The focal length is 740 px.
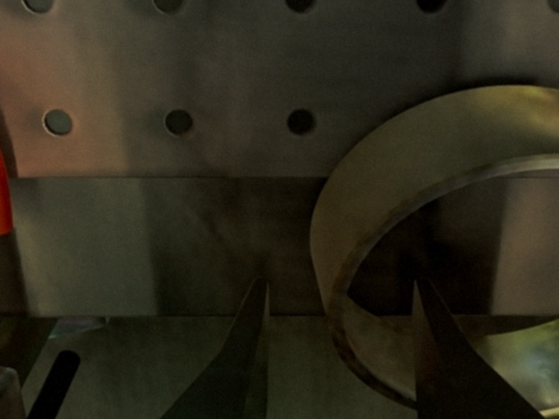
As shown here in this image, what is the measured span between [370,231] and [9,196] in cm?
7.7

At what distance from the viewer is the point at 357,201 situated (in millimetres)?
145

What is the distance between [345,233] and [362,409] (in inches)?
47.07

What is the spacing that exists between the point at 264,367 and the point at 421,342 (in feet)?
0.105

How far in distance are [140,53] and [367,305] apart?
0.086 meters

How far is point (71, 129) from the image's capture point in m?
0.159

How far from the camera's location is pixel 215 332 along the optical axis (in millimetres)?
1222

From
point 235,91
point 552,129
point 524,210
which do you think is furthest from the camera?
point 524,210

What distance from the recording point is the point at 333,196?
6.14 inches

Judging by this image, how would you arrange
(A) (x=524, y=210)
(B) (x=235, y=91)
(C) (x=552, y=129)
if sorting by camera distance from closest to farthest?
1. (C) (x=552, y=129)
2. (B) (x=235, y=91)
3. (A) (x=524, y=210)

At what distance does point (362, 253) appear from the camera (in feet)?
0.465

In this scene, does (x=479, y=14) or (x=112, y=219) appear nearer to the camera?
(x=479, y=14)

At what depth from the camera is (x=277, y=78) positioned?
15.2 centimetres

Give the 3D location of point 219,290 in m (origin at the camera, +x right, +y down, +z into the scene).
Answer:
(-0.015, 0.021, 0.191)

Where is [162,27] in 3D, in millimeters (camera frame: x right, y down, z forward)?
(-23, -36, 149)

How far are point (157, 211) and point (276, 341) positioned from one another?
1.067m

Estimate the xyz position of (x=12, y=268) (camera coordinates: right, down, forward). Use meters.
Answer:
(-0.067, 0.015, 0.190)

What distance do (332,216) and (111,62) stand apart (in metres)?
0.055

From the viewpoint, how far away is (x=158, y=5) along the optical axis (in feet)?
0.488

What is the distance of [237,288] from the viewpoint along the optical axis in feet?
0.624

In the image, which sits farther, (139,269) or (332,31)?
(139,269)

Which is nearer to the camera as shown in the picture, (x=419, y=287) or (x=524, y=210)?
(x=419, y=287)

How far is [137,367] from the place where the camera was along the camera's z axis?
1.259 metres
